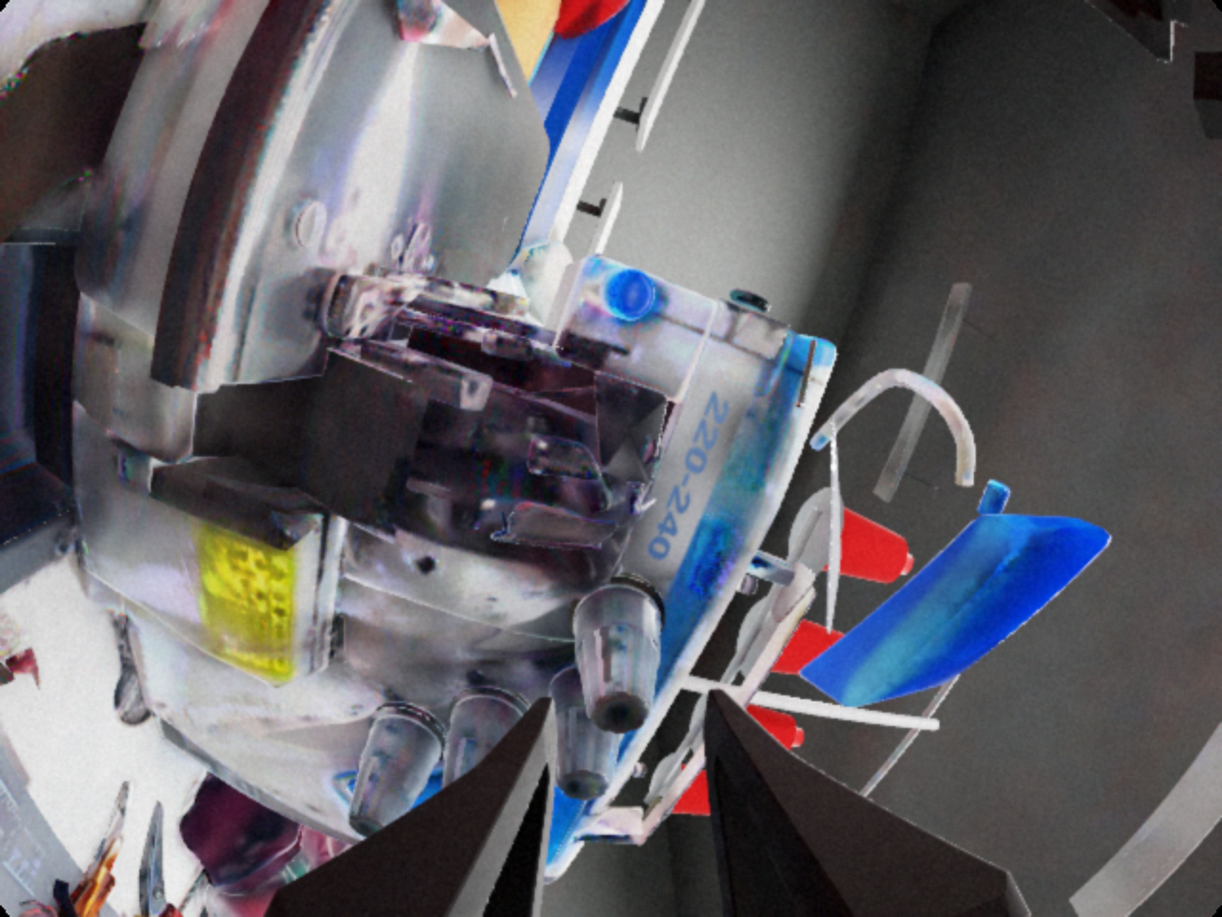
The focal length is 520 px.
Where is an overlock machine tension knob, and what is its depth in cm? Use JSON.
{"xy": [611, 698], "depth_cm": 10.8}
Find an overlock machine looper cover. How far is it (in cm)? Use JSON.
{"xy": [209, 499], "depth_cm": 10.9}
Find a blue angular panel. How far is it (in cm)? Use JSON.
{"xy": [1007, 556], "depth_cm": 13.3}
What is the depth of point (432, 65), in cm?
9.7
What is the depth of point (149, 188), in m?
0.07
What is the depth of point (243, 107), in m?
0.06
